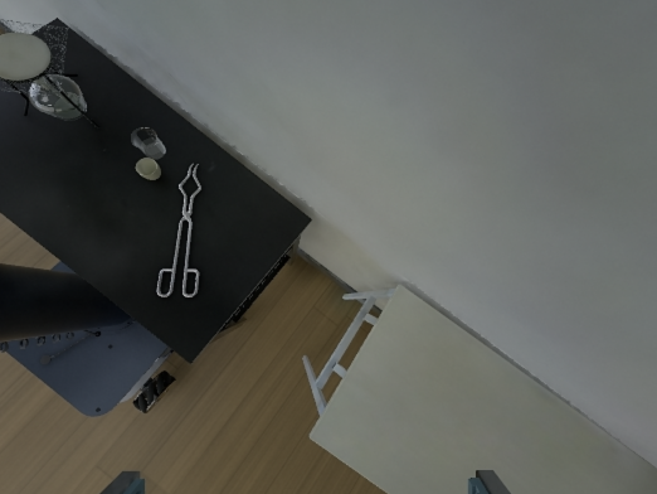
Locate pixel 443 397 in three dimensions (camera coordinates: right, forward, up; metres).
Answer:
(0.269, 0.683, -0.346)

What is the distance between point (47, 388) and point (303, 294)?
1057 mm

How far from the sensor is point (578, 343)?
45.7 cm

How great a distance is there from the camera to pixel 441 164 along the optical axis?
318 mm

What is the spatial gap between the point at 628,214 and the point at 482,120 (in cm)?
14.2

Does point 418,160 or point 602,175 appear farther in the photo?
point 418,160

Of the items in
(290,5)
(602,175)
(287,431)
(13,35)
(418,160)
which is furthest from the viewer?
(287,431)

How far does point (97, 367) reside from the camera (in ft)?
3.301

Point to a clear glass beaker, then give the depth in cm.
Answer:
[147, 136], 66.5 cm

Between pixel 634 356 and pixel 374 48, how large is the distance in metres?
0.518

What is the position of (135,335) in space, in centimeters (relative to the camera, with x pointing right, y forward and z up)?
(-65.6, 103.7, -30.0)

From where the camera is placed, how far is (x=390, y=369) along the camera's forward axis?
26.66 inches

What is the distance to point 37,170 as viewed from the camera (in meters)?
0.647

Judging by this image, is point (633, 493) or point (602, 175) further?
point (633, 493)

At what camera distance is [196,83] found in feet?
1.803

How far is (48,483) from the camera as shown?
116.7 centimetres

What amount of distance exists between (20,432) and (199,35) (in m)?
1.591

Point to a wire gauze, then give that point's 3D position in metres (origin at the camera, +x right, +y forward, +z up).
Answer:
[13,56], at (-0.580, 0.539, 0.353)

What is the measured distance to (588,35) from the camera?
0.156 meters
